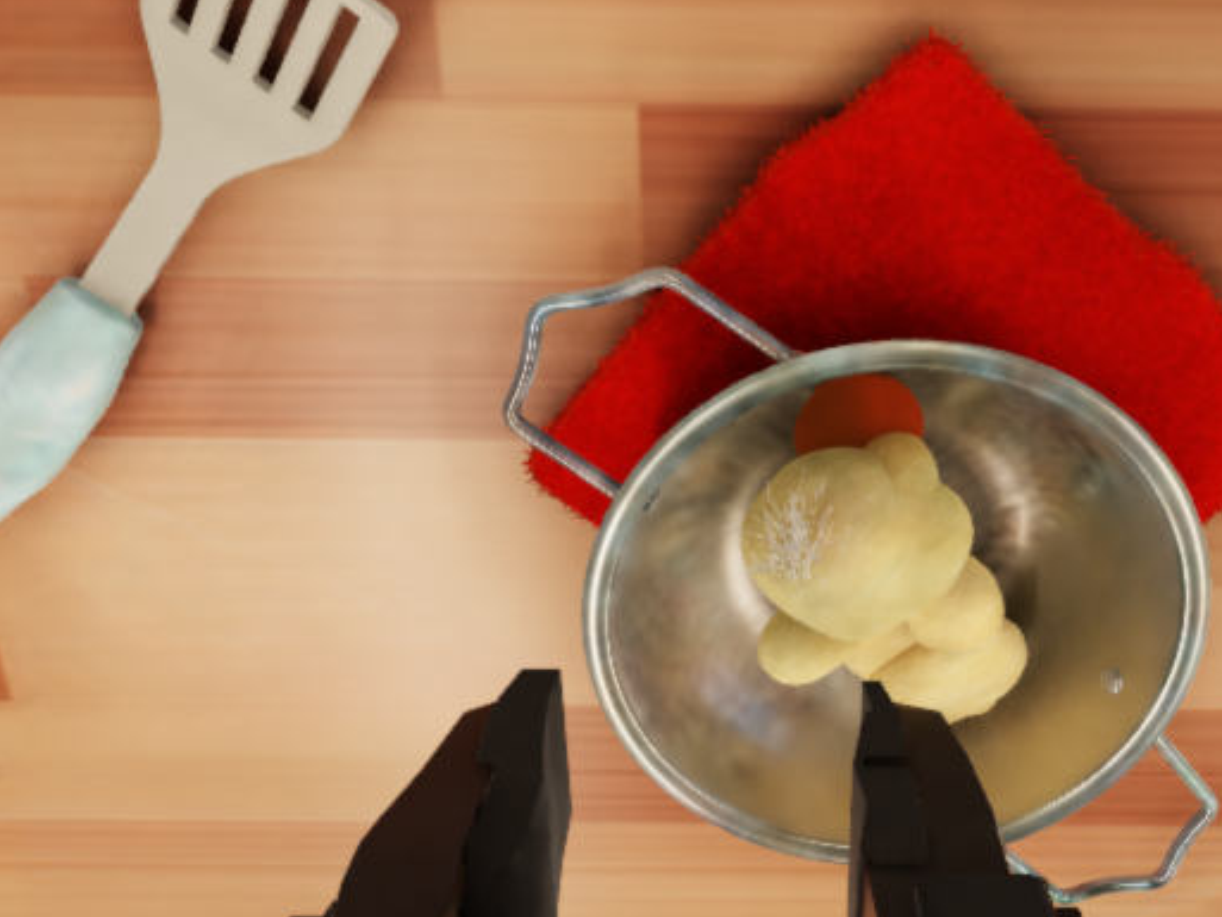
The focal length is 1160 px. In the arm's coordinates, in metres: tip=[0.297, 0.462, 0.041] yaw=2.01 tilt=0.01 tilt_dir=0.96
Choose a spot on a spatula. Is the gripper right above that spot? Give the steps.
Spatula: pixel (77, 351)
Going straight down, the gripper lands at: (720, 509)
Offset right in the image ≈ -0.104 m
Offset up in the image ≈ 0.031 m
Image right, in the arm's axes = (cos(yaw), sin(yaw)) = (cos(2.01), sin(2.01)) = (-0.425, 0.905)
Image up, in the arm's axes = (-sin(yaw), cos(yaw)) = (-0.905, -0.425)
Move = offset right · image right + offset up · image up = -0.104 · (-0.425, 0.905) + 0.031 · (-0.905, -0.425) = (0.016, -0.107) m
New position = tip + move = (0.297, 0.462) + (0.016, -0.107) = (0.313, 0.355) m
Distance to move = √(0.016² + (-0.107)²) = 0.108 m
Lined up (within 0.02 m)? 0.108 ≥ 0.02, so no
